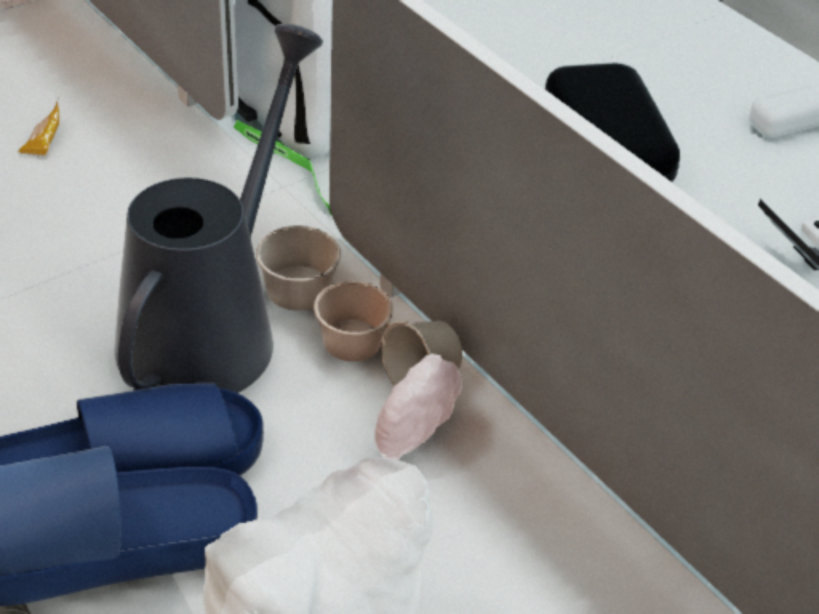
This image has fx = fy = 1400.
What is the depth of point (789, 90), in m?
1.757
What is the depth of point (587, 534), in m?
1.219
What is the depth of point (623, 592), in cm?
117.6
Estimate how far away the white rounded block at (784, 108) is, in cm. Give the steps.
Real span ≈ 5.0 cm
Opposite edges: (780, 92), (790, 132)
Apparent span = √((790 - 780)² + (132 - 92)²) = 41 px
Distance from the camera = focal length × real span / apparent span = 1400 × 5.0 / 41 = 170.7 cm
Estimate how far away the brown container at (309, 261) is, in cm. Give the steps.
Real span ≈ 8.9 cm
Opposite edges: (298, 225), (298, 309)
Apparent span = 309 - 225 = 84 px
Distance from the camera = focal length × real span / apparent span = 1400 × 8.9 / 84 = 148.3 cm
